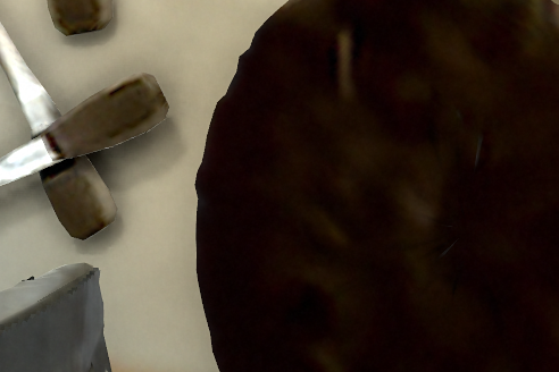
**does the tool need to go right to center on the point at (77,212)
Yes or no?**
No.

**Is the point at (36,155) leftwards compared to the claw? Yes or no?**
Yes.

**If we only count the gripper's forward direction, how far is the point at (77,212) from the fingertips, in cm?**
5 centimeters.

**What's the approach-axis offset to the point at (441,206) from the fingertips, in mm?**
12 millimeters.

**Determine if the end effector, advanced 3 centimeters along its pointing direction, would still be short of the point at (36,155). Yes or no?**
Yes.

